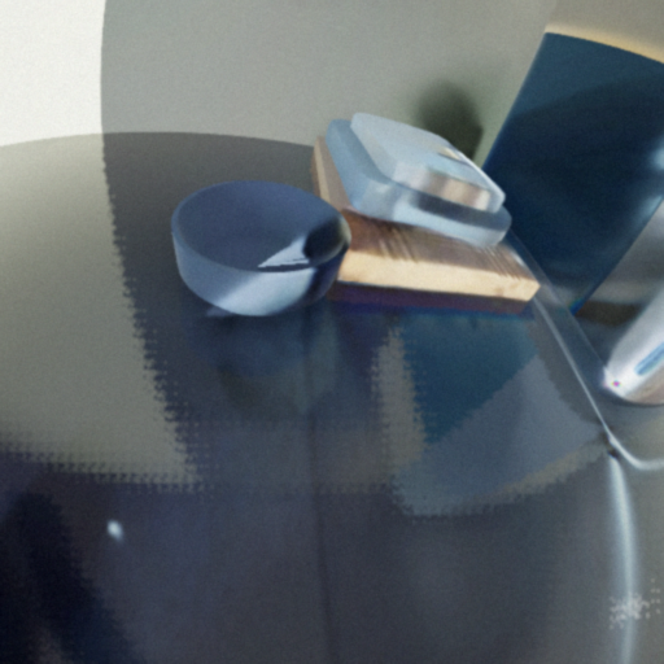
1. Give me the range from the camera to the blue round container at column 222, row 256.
7.2 inches.
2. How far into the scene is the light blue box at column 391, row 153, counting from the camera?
8.1 inches.
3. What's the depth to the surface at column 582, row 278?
8.0 inches.
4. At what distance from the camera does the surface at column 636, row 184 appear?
5.7 inches.
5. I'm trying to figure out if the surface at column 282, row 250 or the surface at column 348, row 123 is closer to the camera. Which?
The surface at column 282, row 250.
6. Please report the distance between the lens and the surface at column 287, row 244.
8.1 inches.
